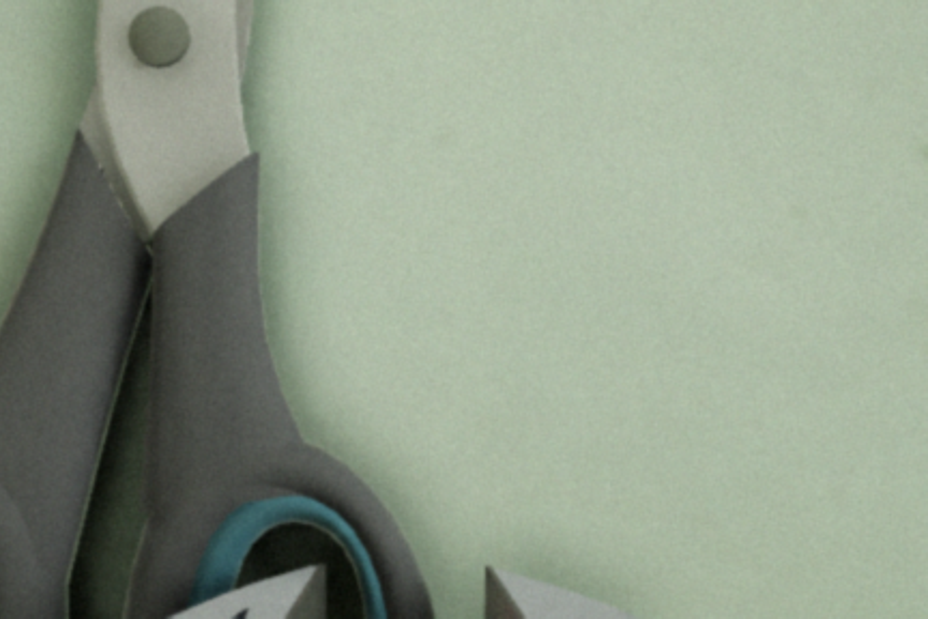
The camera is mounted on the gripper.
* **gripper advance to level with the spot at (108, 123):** 2 centimeters.
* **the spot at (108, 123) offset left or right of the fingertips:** 4 centimeters left.
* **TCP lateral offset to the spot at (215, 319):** 2 centimeters left.
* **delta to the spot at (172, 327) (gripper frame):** 3 centimeters left, then 4 centimeters up, then 1 centimeter forward.
